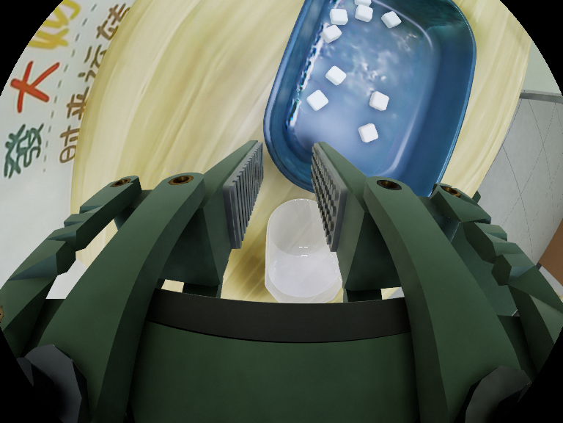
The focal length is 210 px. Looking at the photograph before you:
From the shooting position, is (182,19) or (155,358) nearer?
(155,358)

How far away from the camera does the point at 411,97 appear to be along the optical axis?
0.176m

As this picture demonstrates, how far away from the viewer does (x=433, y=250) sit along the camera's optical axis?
2.2cm

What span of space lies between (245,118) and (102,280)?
212 millimetres

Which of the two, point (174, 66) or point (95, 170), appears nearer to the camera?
point (174, 66)

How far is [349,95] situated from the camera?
7.22 inches

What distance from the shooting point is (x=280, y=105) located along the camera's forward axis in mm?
157

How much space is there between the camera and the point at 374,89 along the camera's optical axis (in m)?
0.178

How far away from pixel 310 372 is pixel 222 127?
0.742ft

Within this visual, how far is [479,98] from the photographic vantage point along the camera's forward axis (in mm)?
162

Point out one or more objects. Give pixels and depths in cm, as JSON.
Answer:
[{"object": "white sugar cube", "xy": [329, 35], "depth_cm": 14.5}]

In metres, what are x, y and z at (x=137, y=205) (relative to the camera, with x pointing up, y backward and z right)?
(0.002, -0.043, -0.035)

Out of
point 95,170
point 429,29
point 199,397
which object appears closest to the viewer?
point 199,397

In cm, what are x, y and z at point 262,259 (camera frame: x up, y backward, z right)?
(-6.3, -27.1, -2.6)

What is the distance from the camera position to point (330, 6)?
0.461 ft

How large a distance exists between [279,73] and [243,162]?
9.8cm

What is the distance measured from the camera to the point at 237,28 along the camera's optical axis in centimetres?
15.8

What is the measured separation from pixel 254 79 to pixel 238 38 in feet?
0.175
